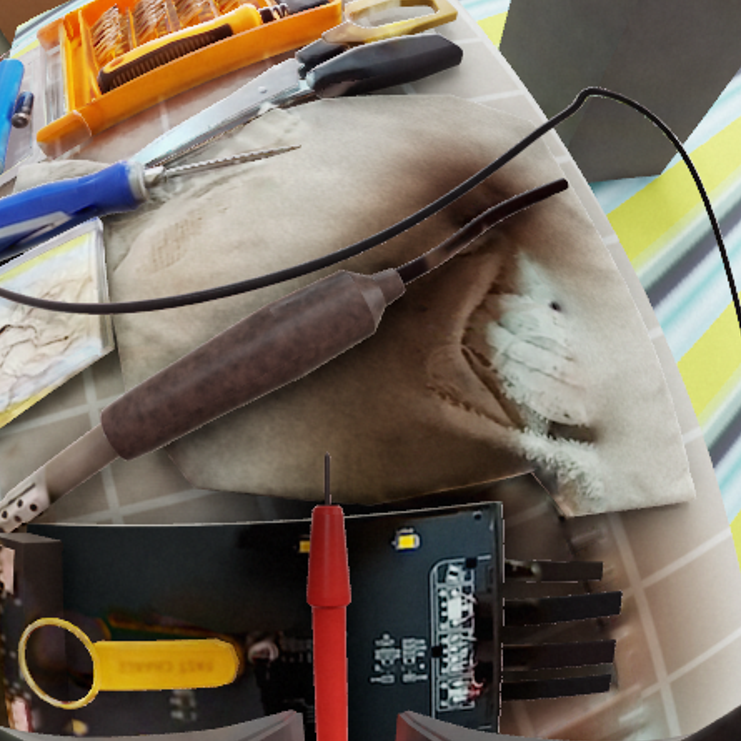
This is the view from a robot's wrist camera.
The scissors at column 397, row 44 is positioned to the gripper's right.
To line the gripper up with the red test probe at column 323, row 565 in its own frame, it must move 22 millimeters up.
Straight-line range from the fingertips to the soldering iron at column 263, row 350: 89 millimeters.
The lateral shift required before the jaws line up with the red test probe at column 323, row 565 is 6 millimeters left.
Moving straight along its axis, the tool tip reaches the level of the scissors at column 397, row 44 after 116 millimeters.
The distance from the fingertips to the point at column 556, row 218 is 154 millimeters.
The left/right gap between the gripper fingers and the point at column 522, row 648 measures 48 millimeters right.
